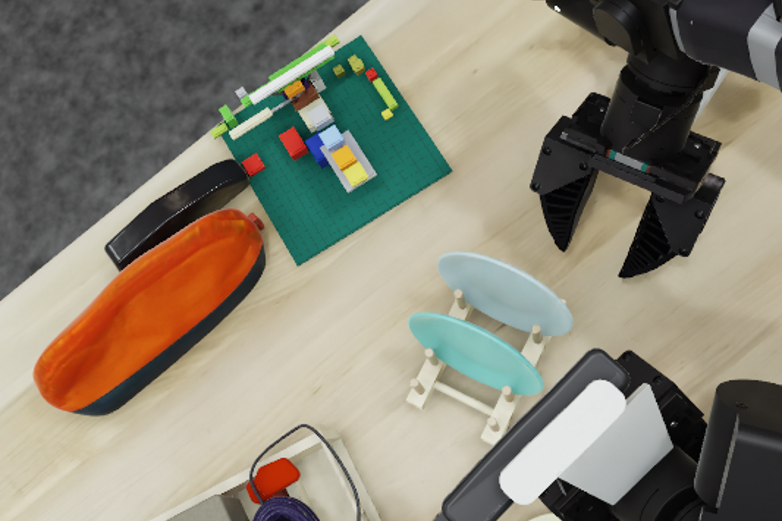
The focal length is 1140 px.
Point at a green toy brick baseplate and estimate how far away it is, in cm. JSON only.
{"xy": [310, 134], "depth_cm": 104.5}
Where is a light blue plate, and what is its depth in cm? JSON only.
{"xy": [506, 303], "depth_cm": 92.3}
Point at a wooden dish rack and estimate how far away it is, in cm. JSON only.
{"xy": [430, 377], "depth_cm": 94.0}
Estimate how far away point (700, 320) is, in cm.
91.2
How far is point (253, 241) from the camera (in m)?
0.985
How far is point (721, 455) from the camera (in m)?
0.596
